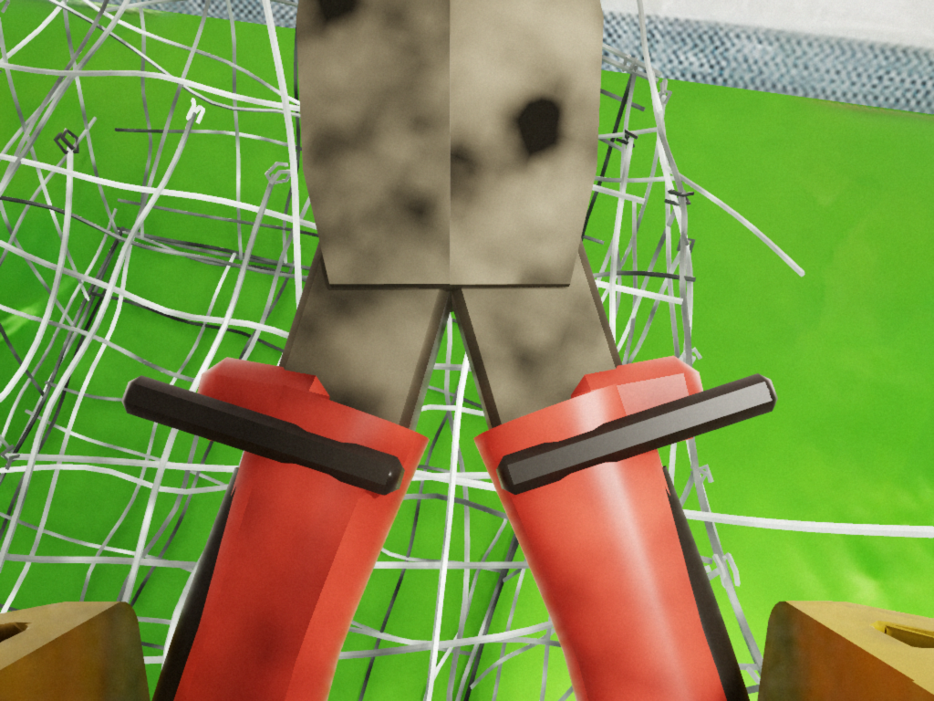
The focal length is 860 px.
Question: How far is the silver wire mesh near [5, 546] laterally from where the fingertips are?
Answer: left 11.9 cm

Question: Fingertips: closer than 10 cm to pixel [108, 287]? Return a boolean.
Answer: false

Question: What distance is the silver wire mesh near [5, 546] from the camera at?
Answer: 22.6 cm

Question: In the wrist camera, up or down from the end effector centerline, how far is pixel [339, 76]?
Answer: up 4.8 cm

Question: What distance lies between pixel [632, 238] and the tips of the gripper?
Answer: 27.4 cm

Question: the depth at pixel [339, 76]?
Answer: 7.5 cm

Question: How far should the hand move laterally to line up with pixel [339, 76]?
Answer: left 1.0 cm

